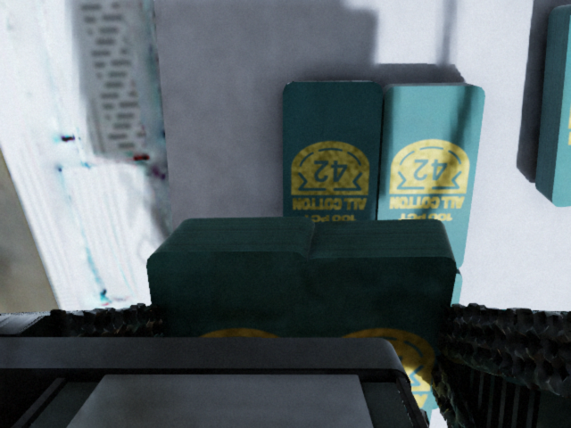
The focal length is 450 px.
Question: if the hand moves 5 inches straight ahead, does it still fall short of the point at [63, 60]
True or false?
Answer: False

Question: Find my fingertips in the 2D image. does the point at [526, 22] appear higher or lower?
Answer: Higher

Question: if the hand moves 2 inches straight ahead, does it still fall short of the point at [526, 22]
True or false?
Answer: True

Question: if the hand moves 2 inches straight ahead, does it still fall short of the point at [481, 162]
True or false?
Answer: True

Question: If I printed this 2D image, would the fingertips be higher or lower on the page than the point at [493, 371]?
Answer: Higher

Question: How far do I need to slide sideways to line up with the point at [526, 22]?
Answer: 3.8 inches right

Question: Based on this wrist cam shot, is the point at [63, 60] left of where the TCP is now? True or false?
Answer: True

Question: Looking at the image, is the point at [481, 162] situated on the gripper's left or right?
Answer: Right

